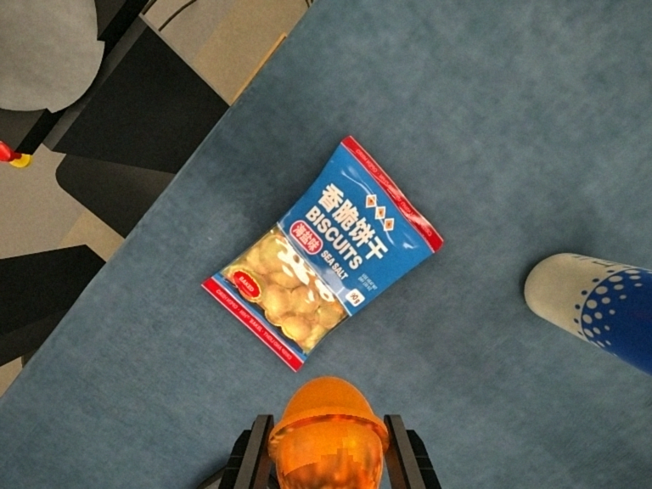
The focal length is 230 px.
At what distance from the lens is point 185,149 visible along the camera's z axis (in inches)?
13.52

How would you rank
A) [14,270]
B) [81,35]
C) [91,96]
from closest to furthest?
1. [81,35]
2. [91,96]
3. [14,270]

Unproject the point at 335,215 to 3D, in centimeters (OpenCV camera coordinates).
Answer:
(0.8, -2.3, 18.1)

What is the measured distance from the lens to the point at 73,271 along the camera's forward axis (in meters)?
0.504

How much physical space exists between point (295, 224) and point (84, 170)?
97.5 centimetres

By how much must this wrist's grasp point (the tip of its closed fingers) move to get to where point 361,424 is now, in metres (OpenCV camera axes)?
(0.013, -0.017, -0.015)

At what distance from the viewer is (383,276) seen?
19.3 centimetres

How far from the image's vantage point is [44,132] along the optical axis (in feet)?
0.653

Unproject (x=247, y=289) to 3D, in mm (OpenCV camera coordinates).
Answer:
(-68, 39, 198)

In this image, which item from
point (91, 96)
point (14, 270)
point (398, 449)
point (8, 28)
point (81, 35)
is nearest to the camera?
point (398, 449)

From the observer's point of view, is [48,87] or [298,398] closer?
[298,398]

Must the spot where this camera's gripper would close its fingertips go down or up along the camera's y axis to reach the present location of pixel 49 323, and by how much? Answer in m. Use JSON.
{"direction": "down", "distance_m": 0.061}

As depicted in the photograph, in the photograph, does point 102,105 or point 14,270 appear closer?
point 102,105

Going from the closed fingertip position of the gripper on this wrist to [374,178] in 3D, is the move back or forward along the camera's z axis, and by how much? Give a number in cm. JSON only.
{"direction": "forward", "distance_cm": 8.9}

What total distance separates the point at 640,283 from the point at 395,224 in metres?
0.155

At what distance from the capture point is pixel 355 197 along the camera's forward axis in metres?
0.181

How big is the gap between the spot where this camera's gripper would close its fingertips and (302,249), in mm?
118

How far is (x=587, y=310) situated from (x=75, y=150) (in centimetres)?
45.3

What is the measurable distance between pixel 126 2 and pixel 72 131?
11.6 centimetres

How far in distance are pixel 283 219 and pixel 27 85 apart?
20.8cm

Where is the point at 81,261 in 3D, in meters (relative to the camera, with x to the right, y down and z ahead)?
(-0.571, 0.039, 0.532)

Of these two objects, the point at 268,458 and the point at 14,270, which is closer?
the point at 268,458

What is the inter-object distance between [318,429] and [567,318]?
0.212 meters

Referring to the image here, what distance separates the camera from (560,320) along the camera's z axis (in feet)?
0.608

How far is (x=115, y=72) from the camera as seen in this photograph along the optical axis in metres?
0.195

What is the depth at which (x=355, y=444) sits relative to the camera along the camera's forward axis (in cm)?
8.4

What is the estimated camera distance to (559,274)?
0.619 feet
